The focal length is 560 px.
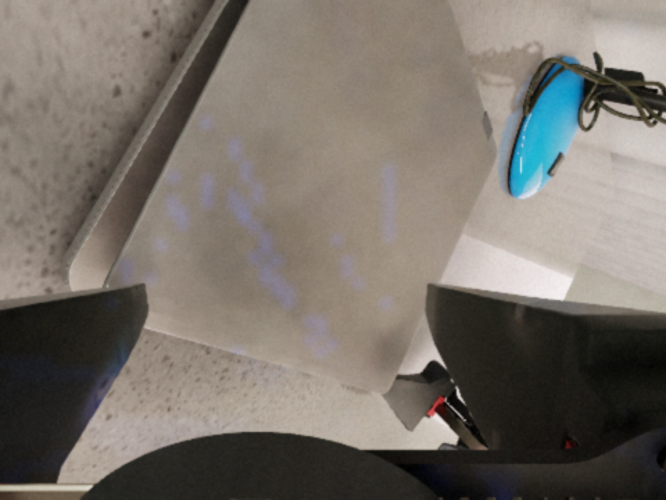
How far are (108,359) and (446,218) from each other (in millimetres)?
303

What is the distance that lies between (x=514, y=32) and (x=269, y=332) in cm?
30.9

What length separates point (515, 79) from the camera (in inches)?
18.46

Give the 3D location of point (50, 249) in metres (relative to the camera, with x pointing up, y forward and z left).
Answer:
(0.000, 0.186, 0.096)

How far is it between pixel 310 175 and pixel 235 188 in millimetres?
48

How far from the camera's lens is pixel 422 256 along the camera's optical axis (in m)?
0.394

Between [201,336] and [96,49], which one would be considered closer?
[96,49]

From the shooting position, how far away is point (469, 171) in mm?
414

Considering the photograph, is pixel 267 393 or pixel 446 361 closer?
pixel 446 361

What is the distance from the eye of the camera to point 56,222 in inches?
7.25

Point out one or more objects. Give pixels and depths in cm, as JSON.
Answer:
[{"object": "blue desk lamp", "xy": [533, 168], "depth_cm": 54.5}]

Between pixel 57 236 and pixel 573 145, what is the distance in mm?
666

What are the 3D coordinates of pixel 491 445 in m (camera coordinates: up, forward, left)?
(-0.044, 0.130, -0.036)

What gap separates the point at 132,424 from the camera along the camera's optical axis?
0.254 m

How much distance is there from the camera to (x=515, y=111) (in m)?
0.498

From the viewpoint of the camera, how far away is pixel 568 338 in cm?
9.9

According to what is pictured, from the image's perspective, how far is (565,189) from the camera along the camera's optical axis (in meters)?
0.771

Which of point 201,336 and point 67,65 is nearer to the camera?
point 67,65
